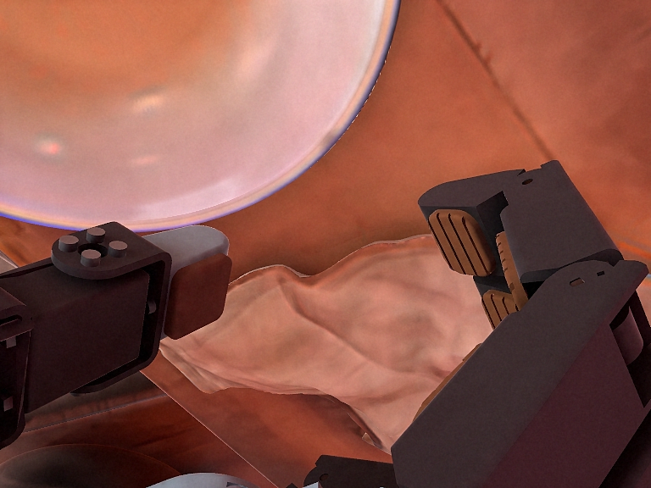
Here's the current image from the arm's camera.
When pixel (185,171) and pixel (281,473) are compared by camera distance, the farther is pixel (281,473).
When pixel (305,329) and pixel (614,129) are compared by camera distance, the farther is pixel (305,329).
When pixel (383,407) and pixel (119,88) are compared by camera distance, the farther is pixel (383,407).
The camera depth at pixel (329,133) is 24cm.
